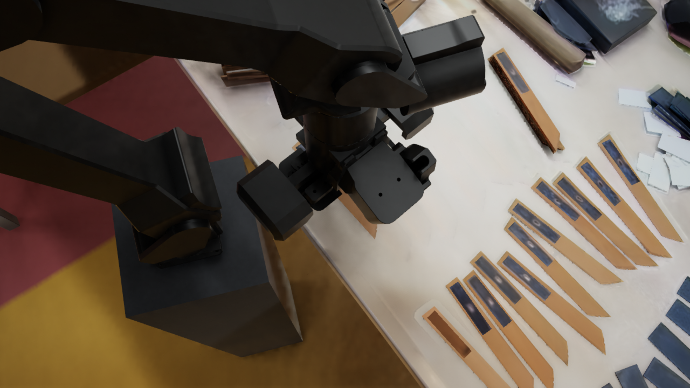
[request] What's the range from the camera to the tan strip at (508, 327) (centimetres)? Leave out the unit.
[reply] 53.2
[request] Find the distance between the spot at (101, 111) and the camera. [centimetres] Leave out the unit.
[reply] 142.6
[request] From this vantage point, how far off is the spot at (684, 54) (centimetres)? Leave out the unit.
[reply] 64.3
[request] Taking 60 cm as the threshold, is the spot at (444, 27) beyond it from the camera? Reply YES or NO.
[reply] NO
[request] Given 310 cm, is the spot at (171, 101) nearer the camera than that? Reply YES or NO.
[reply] YES
